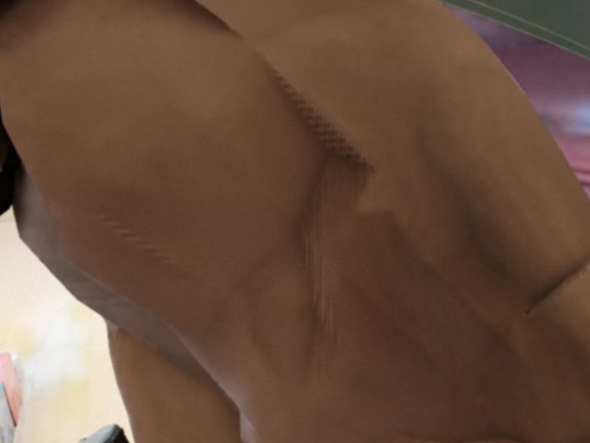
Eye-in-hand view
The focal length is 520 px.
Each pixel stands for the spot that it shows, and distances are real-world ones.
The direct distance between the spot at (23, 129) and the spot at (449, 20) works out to 3.9 centimeters.
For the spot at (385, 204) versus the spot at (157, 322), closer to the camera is the spot at (385, 204).
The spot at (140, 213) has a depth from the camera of 4.8 centimeters.
